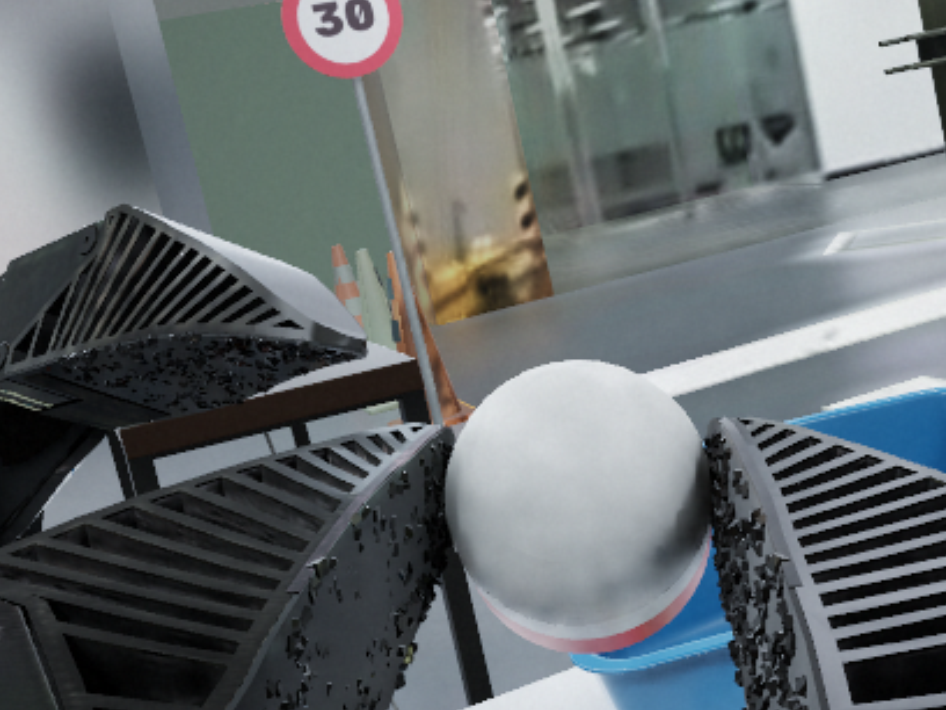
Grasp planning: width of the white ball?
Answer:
1.0 inches
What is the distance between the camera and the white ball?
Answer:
5.3 inches
